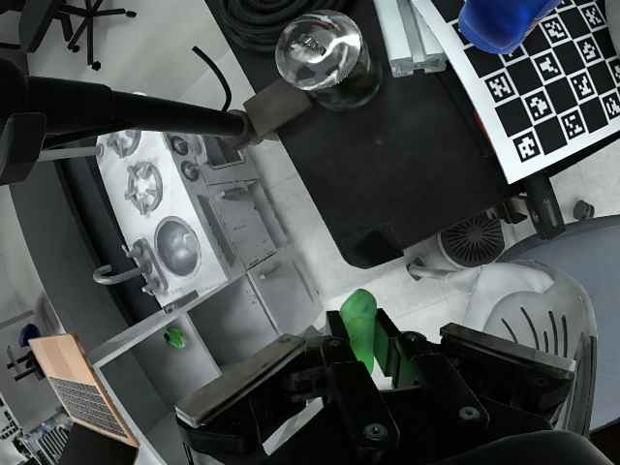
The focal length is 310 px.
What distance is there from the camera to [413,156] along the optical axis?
230mm

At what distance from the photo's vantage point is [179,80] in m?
1.17

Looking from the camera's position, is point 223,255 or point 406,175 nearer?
point 406,175

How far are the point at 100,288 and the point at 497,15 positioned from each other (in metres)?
0.99

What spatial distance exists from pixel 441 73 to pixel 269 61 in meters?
0.15

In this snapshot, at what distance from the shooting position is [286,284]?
0.93 meters

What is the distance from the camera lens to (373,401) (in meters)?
0.07

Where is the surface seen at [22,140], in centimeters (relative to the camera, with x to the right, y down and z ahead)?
(-8.4, -2.7, 6.2)

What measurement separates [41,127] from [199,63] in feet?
4.29

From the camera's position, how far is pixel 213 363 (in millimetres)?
581

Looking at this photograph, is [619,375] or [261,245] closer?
[619,375]

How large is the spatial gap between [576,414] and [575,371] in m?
0.05

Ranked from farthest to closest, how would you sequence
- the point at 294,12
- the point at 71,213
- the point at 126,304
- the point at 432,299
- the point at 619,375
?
1. the point at 432,299
2. the point at 126,304
3. the point at 71,213
4. the point at 619,375
5. the point at 294,12

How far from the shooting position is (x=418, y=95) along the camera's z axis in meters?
0.22

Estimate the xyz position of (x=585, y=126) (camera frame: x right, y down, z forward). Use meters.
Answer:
(0.179, -0.069, 0.140)

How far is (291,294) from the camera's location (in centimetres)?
92.8

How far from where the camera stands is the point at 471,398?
0.232 feet
